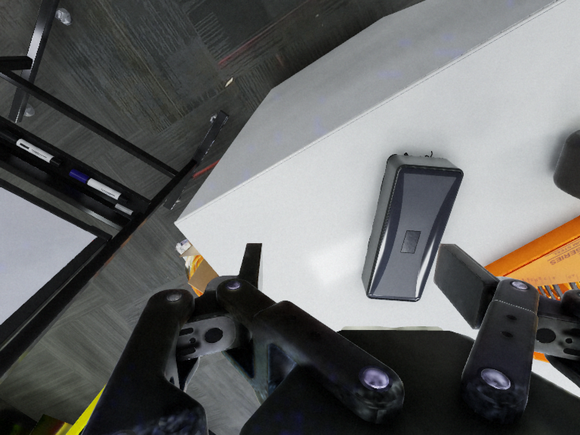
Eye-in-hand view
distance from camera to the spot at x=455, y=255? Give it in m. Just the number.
0.141
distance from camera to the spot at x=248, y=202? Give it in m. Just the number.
0.271
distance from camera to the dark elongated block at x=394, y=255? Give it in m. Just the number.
0.258
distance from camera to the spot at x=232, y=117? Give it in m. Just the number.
1.279
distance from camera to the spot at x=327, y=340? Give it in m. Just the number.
0.079
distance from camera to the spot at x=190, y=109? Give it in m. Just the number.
1.268
